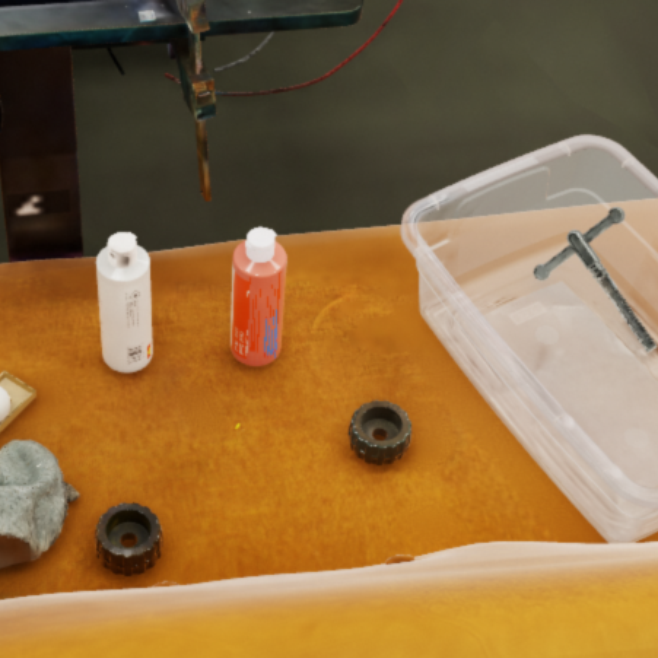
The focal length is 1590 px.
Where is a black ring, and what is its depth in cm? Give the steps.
Location: (374, 423)
Endpoints: (380, 401), (380, 465)
Apparent size = 465 - 401 = 64 px
Physical size: about 6.3 cm
Distance from the camera = focal length * physical size / apparent size = 1590 * 6.3 / 64 = 156.5 cm
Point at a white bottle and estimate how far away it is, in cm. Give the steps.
Location: (118, 302)
Endpoints: (99, 309), (151, 308)
Apparent size = sqrt((151 - 99)^2 + (309 - 308)^2) = 52 px
Physical size: about 4.9 cm
Distance from the camera = focal length * physical size / apparent size = 1590 * 4.9 / 52 = 149.8 cm
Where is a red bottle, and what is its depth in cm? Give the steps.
Location: (253, 317)
Endpoints: (232, 302), (284, 304)
Apparent size = sqrt((284 - 232)^2 + (304 - 302)^2) = 52 px
Physical size: about 5.0 cm
Distance from the camera = focal length * physical size / apparent size = 1590 * 5.0 / 52 = 152.9 cm
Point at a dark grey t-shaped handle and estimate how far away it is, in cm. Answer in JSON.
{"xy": [578, 240], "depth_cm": 165.4}
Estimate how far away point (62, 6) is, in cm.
145.4
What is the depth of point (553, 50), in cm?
268.9
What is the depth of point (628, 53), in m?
2.698
